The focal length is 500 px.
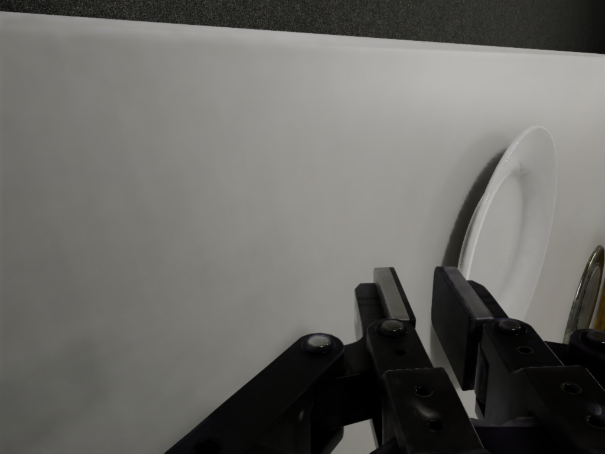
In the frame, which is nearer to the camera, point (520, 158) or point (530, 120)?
point (520, 158)

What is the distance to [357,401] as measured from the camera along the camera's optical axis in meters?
0.117

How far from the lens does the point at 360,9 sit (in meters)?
1.656

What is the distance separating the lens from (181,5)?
1.145 m

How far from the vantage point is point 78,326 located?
0.434 ft

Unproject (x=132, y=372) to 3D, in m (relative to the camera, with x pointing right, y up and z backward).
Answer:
(-0.050, -0.043, -0.149)

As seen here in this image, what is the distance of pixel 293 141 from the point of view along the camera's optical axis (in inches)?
7.16

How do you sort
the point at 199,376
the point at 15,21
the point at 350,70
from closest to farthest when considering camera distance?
the point at 15,21 → the point at 199,376 → the point at 350,70

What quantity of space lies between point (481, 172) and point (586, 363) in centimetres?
23.7

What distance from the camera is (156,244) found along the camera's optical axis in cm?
14.6

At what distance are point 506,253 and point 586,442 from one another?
13.60 inches

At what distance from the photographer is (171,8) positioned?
1.128 m

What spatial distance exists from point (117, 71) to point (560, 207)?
52.1 centimetres

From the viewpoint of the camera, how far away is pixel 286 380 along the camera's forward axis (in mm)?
104

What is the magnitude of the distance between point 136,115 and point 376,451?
9.9cm

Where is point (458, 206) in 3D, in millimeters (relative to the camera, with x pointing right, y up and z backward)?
(98, 13, -315)

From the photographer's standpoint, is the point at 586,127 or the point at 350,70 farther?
the point at 586,127

